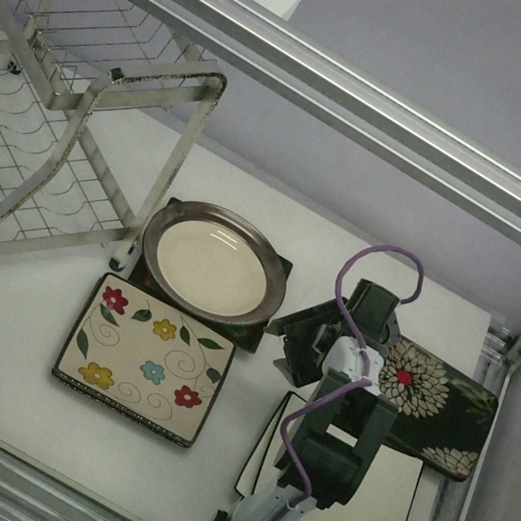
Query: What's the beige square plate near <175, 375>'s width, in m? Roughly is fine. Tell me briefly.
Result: The beige square plate near <175, 375> is roughly 0.2 metres across.
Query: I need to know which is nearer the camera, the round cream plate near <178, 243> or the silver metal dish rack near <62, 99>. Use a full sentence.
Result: Between the round cream plate near <178, 243> and the silver metal dish rack near <62, 99>, the lens is nearest to the silver metal dish rack.
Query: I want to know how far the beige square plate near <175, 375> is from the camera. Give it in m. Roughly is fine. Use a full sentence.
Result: The beige square plate near <175, 375> has a depth from the camera of 2.6 metres.
